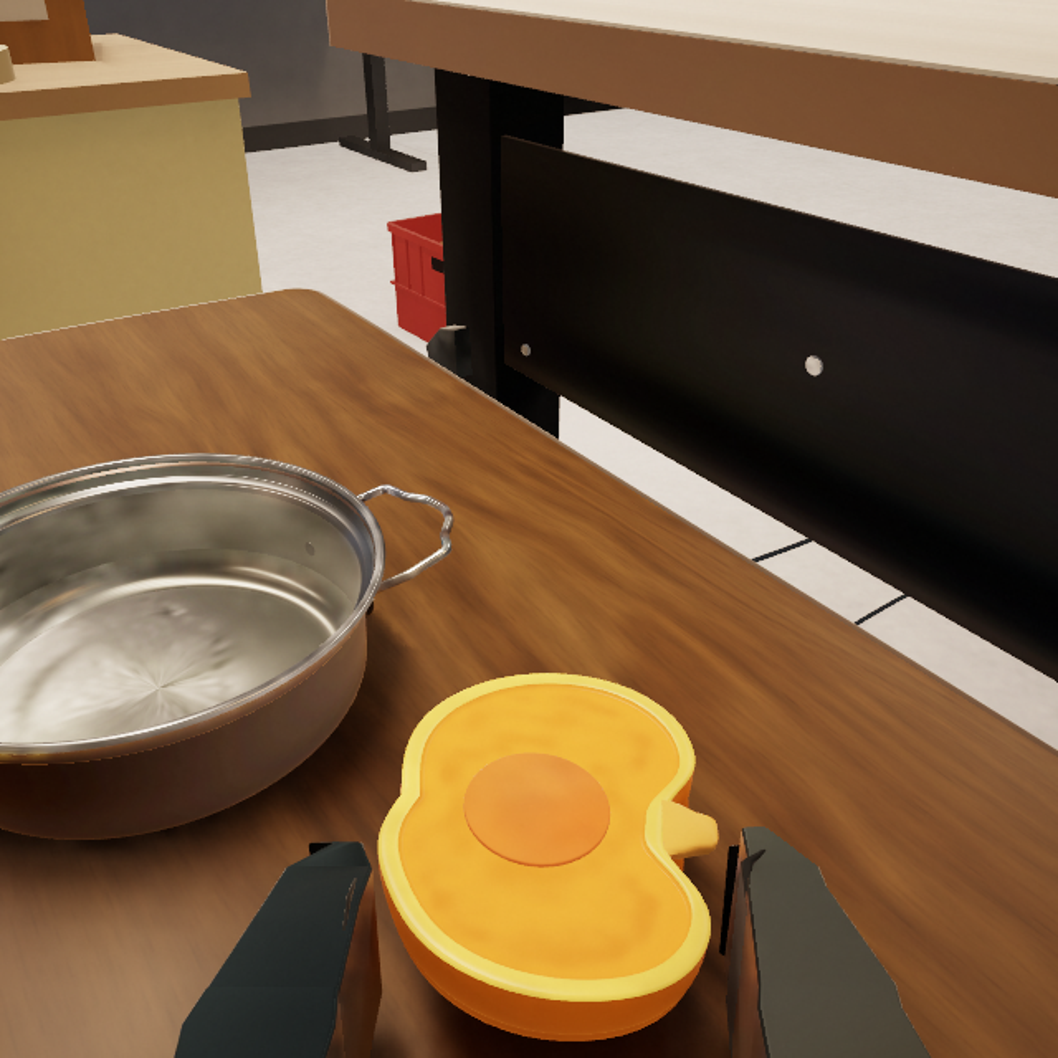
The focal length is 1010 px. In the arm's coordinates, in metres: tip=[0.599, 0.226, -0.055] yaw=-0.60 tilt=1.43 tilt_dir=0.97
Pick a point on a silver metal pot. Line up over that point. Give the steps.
Silver metal pot: pixel (228, 681)
Where the gripper would land: (550, 986)
Gap right in the image: about -0.066 m
Gap up in the image: about 0.070 m
Image right, in the arm's axes = (cos(yaw), sin(yaw)) = (cos(-0.60), sin(-0.60)) = (0.825, -0.565)
Image up, in the arm's axes = (-sin(yaw), cos(yaw)) = (0.565, 0.825)
Move = gap right * image right + gap up * image up = -0.066 * (0.825, -0.565) + 0.070 * (0.565, 0.825) = (-0.015, 0.095) m
New position = tip + move = (0.599, 0.226) + (-0.015, 0.095) = (0.584, 0.321) m
Length of the move = sqrt((-0.015)^2 + 0.095^2) = 0.096 m
Already lined up (within 0.02 m)? 0.096 >= 0.02, so no
